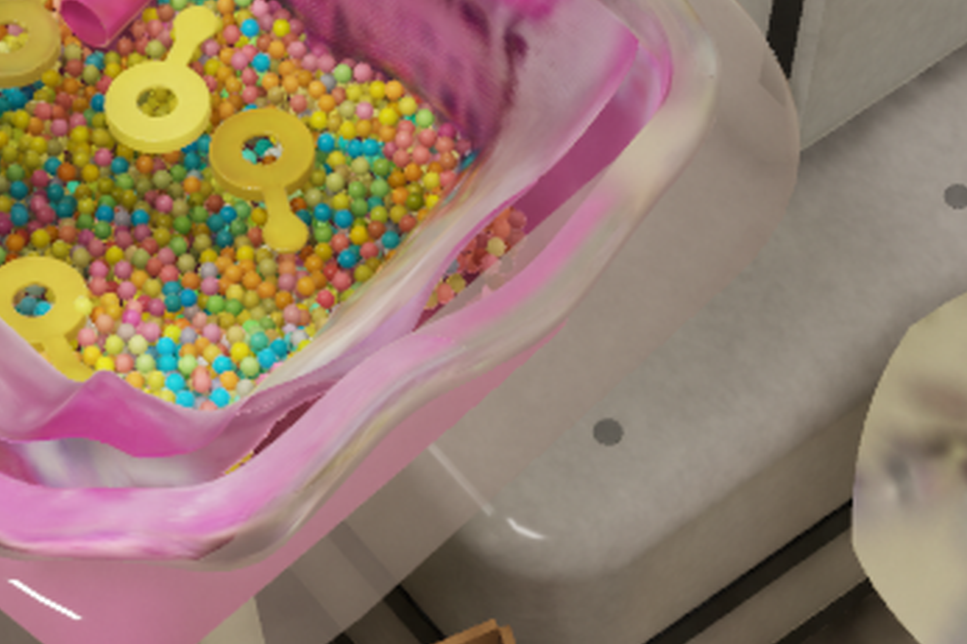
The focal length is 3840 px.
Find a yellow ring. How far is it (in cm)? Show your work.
Pixel: (296, 157)
Endpoints: (218, 181), (306, 181)
Size in pixels = 306 - 218 = 88 px
True size ~ 2.7 cm
Depth = focal length * true size / size in pixels = 3840 * 2.7 / 88 = 117.8 cm
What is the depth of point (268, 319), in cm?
114.8
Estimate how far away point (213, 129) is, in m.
1.196
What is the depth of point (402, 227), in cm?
116.6
